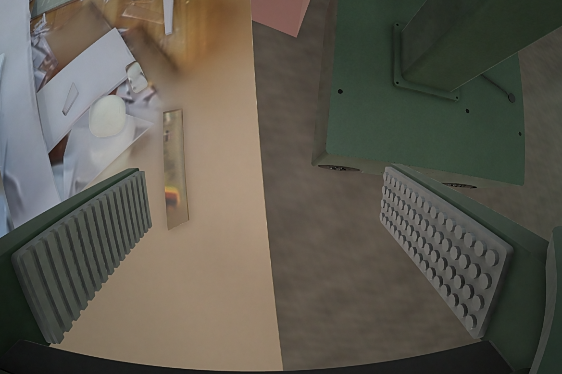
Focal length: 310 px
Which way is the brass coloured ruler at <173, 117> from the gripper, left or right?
Left.

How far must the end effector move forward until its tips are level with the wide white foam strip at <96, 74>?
0.175 m.

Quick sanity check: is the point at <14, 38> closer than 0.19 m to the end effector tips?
No.

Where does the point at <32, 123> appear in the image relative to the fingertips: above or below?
Above.

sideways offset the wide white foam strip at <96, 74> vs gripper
0.179 m to the left.

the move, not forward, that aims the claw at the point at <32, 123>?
0.248 m to the left, 0.035 m up.

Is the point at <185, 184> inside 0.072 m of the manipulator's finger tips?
No.

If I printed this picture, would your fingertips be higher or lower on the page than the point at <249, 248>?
Higher.

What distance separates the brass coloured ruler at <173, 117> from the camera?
0.262 m.

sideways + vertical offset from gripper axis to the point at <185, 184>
0.075 m to the left, 0.037 m down.

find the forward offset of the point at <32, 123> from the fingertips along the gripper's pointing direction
0.142 m.

